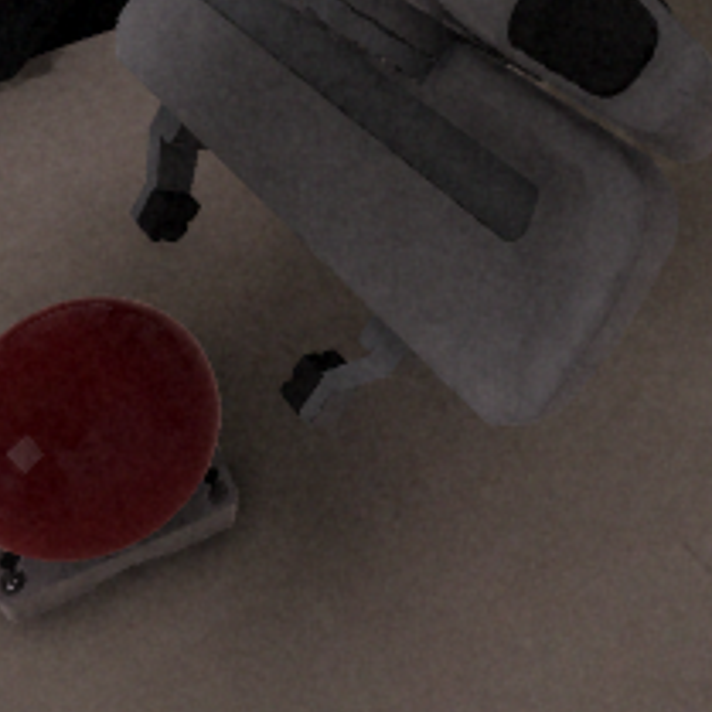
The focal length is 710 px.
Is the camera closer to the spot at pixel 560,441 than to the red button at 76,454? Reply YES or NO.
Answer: NO
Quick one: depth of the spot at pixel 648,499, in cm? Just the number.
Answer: 31.4
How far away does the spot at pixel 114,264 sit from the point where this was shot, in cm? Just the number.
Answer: 33.1
